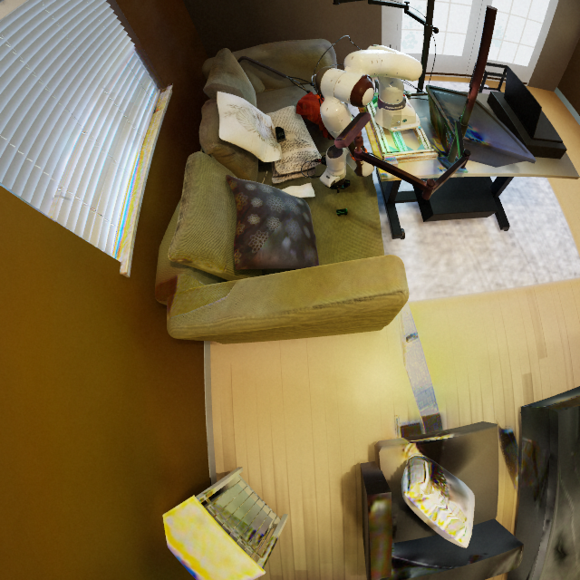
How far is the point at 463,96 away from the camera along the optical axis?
105.9 centimetres

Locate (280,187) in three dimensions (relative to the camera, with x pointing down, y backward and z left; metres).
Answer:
(-0.587, -1.635, 0.054)

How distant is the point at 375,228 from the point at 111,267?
1.23 metres

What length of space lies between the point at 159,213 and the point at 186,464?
1.36 metres

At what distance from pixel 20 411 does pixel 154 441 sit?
714 millimetres

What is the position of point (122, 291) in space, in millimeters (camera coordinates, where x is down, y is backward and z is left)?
(6, -1115, 700)

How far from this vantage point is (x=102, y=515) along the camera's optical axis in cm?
70.4

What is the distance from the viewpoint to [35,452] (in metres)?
0.55

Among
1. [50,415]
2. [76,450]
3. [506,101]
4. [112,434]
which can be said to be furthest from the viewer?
[506,101]

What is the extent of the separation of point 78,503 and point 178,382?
2.828ft

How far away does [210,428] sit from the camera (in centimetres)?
171.4

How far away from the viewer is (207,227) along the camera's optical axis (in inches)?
46.59

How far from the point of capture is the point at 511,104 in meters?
1.07

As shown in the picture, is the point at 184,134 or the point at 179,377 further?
the point at 184,134

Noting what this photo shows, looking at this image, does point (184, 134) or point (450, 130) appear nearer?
point (450, 130)

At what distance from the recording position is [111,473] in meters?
0.83

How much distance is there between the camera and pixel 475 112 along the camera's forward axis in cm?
101.4
